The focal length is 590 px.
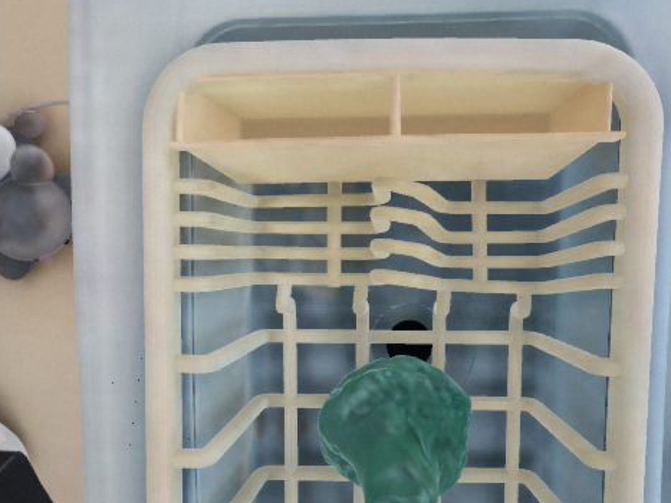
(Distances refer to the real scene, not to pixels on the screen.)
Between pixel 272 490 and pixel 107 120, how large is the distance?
0.463ft

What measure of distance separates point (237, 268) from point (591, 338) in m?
0.115

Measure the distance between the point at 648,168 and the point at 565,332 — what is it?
70 mm

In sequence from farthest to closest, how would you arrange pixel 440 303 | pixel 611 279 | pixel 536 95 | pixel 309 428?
pixel 309 428 → pixel 440 303 → pixel 536 95 → pixel 611 279

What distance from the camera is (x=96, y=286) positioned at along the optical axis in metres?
0.169

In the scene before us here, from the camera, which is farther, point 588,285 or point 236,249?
point 236,249

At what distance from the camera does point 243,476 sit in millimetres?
207

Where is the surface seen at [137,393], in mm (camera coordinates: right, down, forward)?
(-55, 40, 169)

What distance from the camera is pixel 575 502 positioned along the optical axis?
0.180 metres

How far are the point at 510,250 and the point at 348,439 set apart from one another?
8.9 centimetres

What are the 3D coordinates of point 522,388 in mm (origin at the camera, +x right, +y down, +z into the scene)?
(68, 50, 209)

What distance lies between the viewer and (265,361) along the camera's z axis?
0.220 m

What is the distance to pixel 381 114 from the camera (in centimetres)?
19.0

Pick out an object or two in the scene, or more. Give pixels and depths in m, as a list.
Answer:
- green toy broccoli (410, 439): 0.162 m
- yellow dish rack (566, 94): 0.166 m

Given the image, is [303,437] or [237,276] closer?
[237,276]

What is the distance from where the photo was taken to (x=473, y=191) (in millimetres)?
188

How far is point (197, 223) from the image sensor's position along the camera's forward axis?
0.520 ft

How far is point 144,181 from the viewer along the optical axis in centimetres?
15.8
